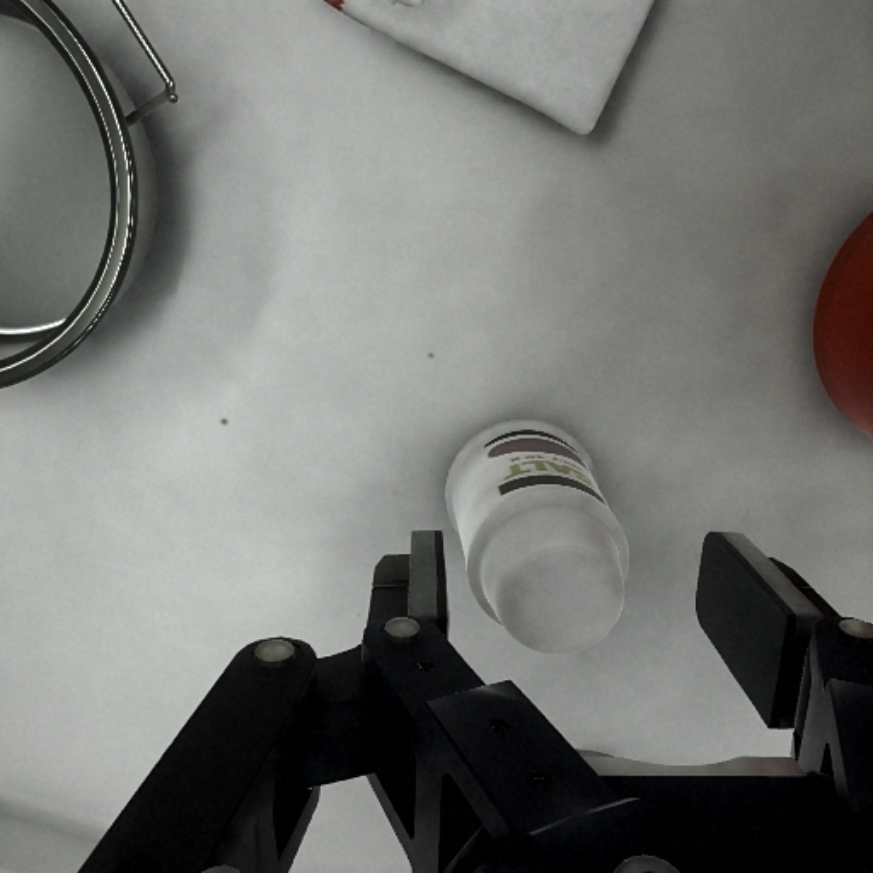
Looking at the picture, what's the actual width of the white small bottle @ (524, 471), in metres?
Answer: Probably around 0.037 metres.
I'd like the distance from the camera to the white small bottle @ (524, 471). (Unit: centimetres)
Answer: 20.0 centimetres from the camera.
